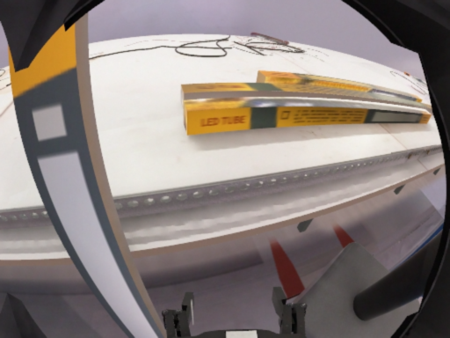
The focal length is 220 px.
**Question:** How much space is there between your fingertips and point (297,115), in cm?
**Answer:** About 36.6 cm

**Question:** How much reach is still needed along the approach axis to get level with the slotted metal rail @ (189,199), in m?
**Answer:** About 0.090 m

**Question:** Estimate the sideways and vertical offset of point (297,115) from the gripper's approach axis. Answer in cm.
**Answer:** 14.3 cm right / 19.7 cm up

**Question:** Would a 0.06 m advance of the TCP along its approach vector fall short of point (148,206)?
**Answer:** Yes

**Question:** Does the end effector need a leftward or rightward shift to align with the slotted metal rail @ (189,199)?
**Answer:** Left

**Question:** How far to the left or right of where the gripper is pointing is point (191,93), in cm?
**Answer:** 7.3 cm left

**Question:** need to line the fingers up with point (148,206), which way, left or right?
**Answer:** Left

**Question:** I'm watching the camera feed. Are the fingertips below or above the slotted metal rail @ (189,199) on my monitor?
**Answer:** Below

